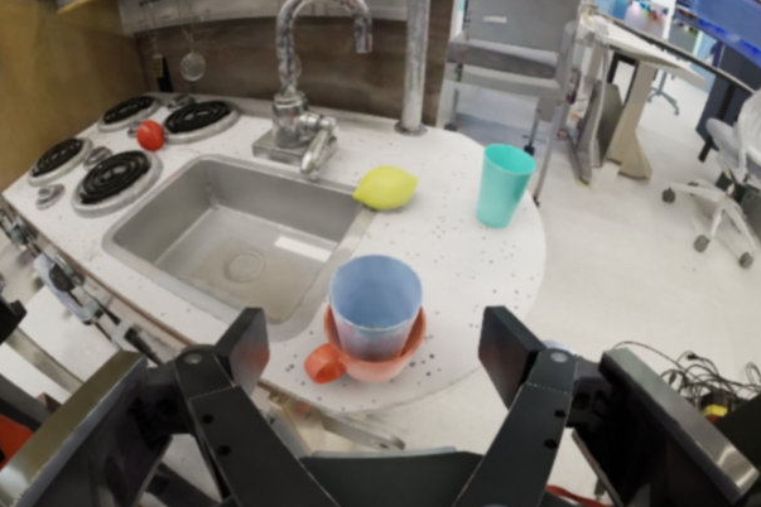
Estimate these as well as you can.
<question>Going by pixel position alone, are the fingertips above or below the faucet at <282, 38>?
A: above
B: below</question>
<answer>B</answer>
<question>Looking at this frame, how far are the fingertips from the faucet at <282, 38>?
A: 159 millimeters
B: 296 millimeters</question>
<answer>B</answer>
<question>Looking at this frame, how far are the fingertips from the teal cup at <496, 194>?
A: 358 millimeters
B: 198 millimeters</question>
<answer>B</answer>
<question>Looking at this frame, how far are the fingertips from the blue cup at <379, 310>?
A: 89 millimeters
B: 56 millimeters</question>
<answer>A</answer>
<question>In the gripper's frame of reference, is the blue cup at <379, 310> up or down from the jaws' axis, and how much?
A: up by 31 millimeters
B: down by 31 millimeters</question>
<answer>B</answer>
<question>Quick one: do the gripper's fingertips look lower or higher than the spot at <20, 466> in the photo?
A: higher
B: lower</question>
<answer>A</answer>
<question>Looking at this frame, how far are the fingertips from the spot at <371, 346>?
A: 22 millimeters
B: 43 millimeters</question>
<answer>B</answer>
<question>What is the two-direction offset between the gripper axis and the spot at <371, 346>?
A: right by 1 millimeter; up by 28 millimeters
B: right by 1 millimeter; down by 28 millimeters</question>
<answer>B</answer>
